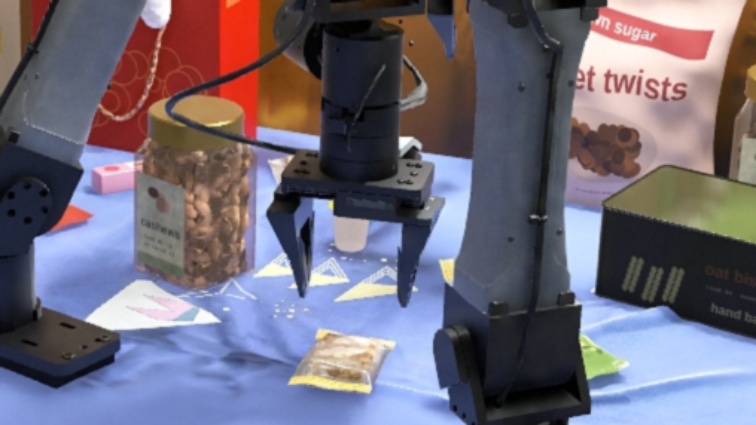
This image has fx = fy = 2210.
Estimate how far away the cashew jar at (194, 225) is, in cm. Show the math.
Actual size ≈ 11.7 cm
Endpoints: (193, 292), (196, 150)
Size in pixels = sqrt((196 - 193)^2 + (292 - 150)^2) = 142 px
Depth = focal length * actual size / size in pixels = 2210 * 11.7 / 142 = 182.1 cm
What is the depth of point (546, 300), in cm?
138.3
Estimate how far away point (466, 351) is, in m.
1.382
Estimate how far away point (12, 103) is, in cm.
161.0
